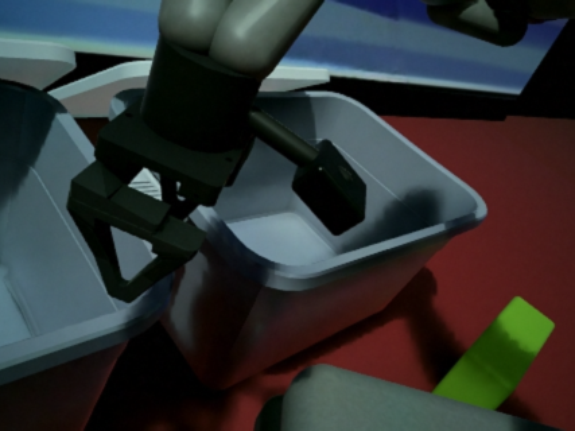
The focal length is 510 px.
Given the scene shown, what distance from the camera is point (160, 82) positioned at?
0.25 metres

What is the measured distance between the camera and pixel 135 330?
15.41 inches

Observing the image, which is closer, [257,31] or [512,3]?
[257,31]

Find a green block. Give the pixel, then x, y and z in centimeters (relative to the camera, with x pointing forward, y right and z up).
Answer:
[515, 340], at (75.1, 34.0, -18.6)

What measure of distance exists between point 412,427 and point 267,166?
0.56 meters

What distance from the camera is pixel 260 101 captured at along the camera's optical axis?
0.83 m

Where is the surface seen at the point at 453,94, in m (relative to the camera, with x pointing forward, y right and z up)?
(1.978, 0.651, 0.473)

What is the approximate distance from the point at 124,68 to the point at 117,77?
1.9 centimetres

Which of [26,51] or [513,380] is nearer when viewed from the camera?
[26,51]

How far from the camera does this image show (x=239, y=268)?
0.49 meters

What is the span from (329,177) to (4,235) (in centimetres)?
56.2

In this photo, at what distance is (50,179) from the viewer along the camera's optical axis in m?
0.58

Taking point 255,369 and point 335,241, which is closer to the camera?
point 255,369

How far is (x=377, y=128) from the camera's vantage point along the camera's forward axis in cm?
93.2

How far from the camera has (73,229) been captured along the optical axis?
0.55 meters

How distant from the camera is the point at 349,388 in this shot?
0.50m

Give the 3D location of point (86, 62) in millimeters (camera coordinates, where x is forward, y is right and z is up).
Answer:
(1080, -427, 326)

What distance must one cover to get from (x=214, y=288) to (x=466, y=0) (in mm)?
385
